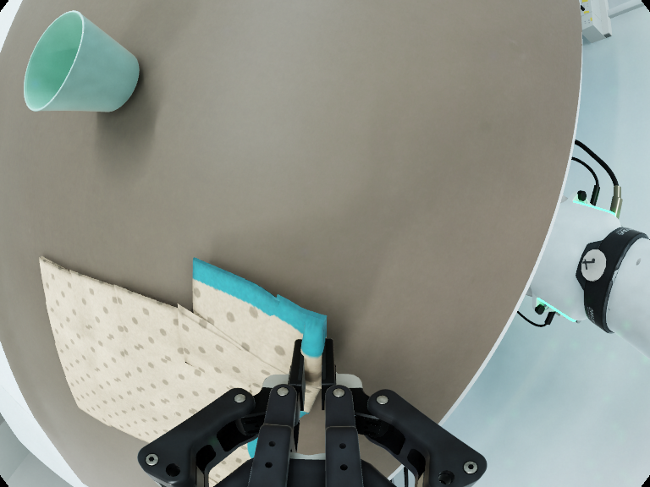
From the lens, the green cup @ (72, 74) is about 3.8 inches away.
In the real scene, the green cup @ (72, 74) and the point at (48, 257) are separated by 9.7 inches, point to point.
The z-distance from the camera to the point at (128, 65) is 5.8 inches.
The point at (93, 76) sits 4.6 inches from the camera.
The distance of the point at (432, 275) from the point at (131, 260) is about 10.6 inches.
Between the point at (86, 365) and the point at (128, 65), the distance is 14.1 inches.
